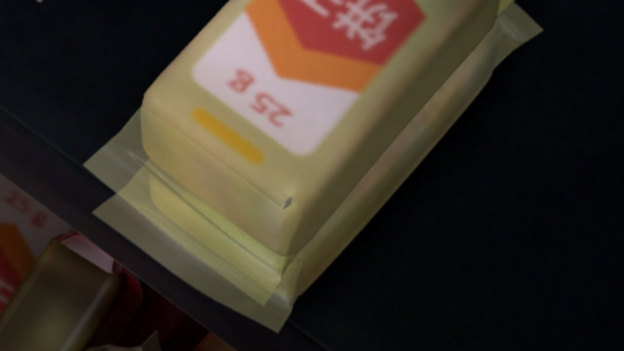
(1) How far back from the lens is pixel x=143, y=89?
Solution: 40.3 cm.
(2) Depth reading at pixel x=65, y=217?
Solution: 41.2 cm.
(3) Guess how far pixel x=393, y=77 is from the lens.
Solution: 35.4 cm.
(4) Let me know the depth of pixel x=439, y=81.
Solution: 37.3 cm.
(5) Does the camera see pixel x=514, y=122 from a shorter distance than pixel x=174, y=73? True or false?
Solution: False.
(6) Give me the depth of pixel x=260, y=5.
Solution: 35.9 cm.
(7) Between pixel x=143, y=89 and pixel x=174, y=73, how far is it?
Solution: 5.3 cm.
